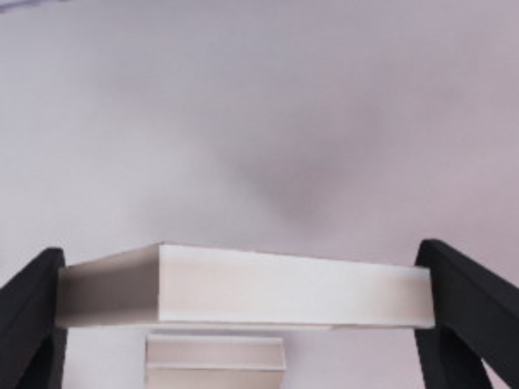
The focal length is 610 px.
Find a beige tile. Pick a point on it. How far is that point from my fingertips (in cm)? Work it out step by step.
Where the fingertips would meet: pixel (238, 270), depth ≈ 11.1 cm
Beige tile: pixel (228, 299), depth ≈ 7.9 cm
Forward = object depth - fingertip depth = 7.9 - 11.1 = -3.2 cm
Right of the fingertips ≈ -0.4 cm
Down from the fingertips ≈ -0.1 cm
Total distance = √(forward² + right² + down²) = √((-3.2)² + (-0.4)² + (-0.1)²) = 3.2 cm
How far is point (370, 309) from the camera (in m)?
0.093
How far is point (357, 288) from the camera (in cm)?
9.2
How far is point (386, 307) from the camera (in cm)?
9.5
